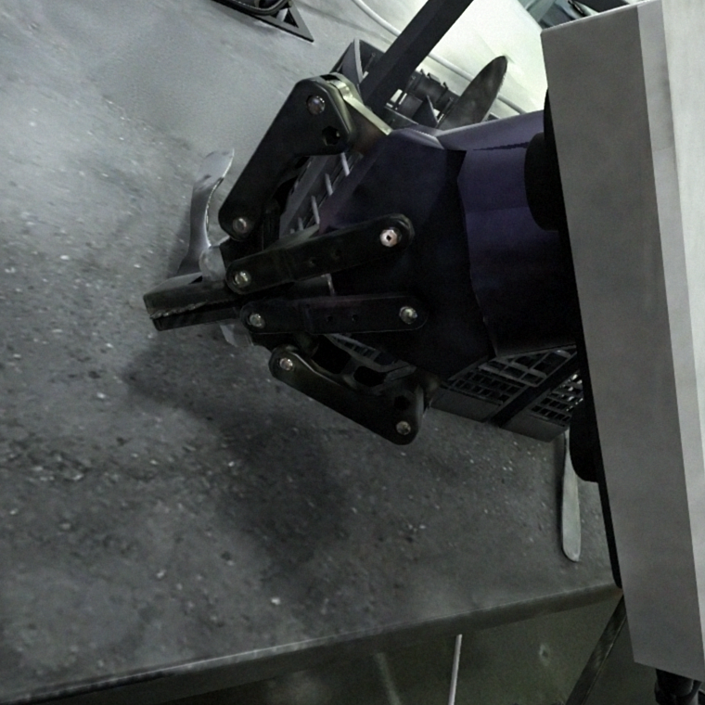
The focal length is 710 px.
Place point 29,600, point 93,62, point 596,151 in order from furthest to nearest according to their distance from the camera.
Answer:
point 93,62, point 29,600, point 596,151

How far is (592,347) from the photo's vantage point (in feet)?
0.428

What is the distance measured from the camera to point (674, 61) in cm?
10.9

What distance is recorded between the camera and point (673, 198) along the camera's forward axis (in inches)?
4.44

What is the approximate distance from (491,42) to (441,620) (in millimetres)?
1050

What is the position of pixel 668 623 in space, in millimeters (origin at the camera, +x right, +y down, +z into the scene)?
(66, 57, 148)

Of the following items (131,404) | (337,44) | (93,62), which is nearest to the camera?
(131,404)

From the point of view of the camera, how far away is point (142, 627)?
0.812ft

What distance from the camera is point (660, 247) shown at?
0.115 metres

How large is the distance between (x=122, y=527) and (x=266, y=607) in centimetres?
6.4

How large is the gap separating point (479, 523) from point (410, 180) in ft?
0.733

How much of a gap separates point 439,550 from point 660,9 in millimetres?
287

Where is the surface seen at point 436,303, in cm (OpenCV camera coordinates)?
(2.7, -1.6, 22.9)

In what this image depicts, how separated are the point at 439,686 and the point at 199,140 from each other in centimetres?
133.9

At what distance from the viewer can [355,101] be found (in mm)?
222

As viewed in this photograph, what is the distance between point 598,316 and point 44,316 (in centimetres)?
25.6

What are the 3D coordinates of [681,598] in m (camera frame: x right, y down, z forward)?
(0.067, 0.050, 0.144)

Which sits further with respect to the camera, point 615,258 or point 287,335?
point 287,335

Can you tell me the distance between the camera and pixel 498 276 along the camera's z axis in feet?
0.631

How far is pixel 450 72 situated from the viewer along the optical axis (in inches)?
35.30

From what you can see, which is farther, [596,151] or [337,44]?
[337,44]

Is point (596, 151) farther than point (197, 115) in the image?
No

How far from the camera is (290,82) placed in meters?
0.612
